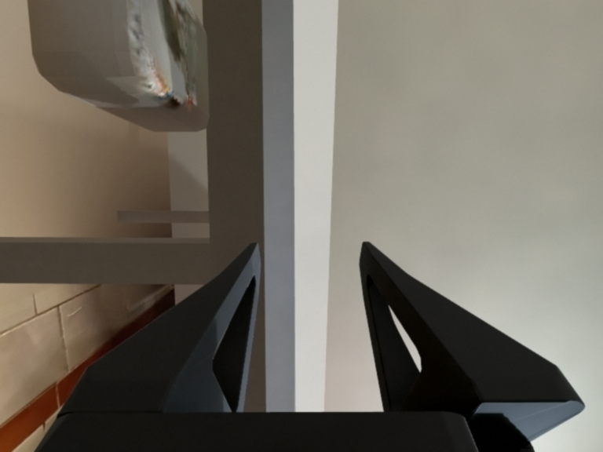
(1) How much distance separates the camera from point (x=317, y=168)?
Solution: The camera is 11.6 centimetres from point (x=317, y=168).
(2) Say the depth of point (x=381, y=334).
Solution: 10.2 centimetres from the camera.
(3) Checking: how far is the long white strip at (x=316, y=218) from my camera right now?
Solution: The depth is 12.2 centimetres.
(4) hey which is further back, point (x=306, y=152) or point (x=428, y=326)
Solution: Point (x=306, y=152) is further away.
